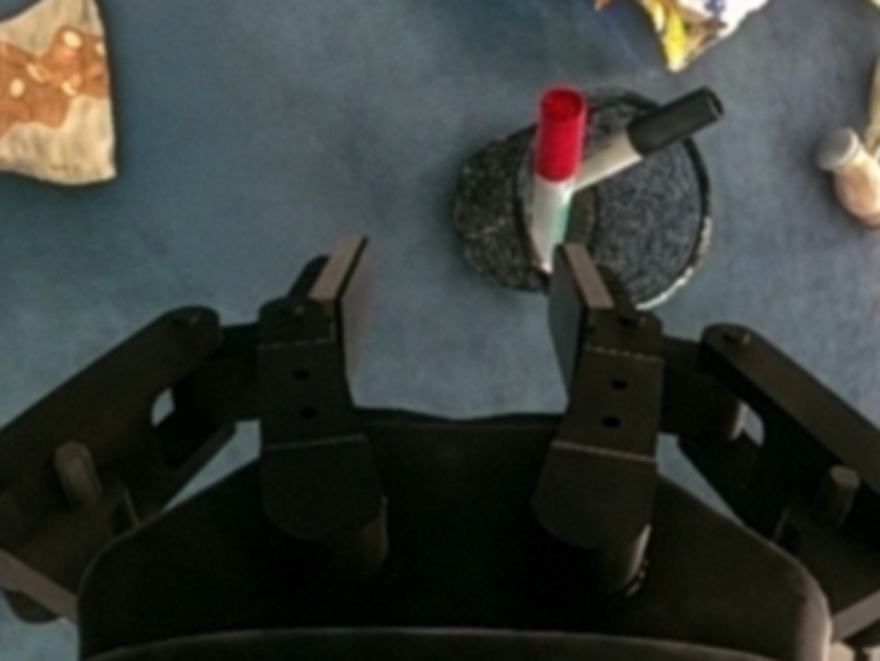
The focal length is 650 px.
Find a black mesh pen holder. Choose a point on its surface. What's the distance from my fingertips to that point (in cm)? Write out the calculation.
Where the fingertips would meet: pixel (461, 285), depth ≈ 15.4 cm
Black mesh pen holder: pixel (479, 176), depth ≈ 28.8 cm
Ahead = object depth − fingertip depth = 28.8 − 15.4 = 13.4 cm
Right of the fingertips ≈ 0.7 cm
Down from the fingertips ≈ -4.3 cm
Straight-line distance = √(ahead² + right² + down²) = √(13.4² + 0.7² + (-4.3)²) = 14.1 cm
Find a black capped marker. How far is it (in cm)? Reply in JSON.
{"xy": [612, 156], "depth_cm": 25.1}
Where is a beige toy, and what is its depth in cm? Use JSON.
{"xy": [854, 189], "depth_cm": 37.8}
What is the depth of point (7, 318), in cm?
26.1
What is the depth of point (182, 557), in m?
0.06
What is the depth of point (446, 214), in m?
0.32
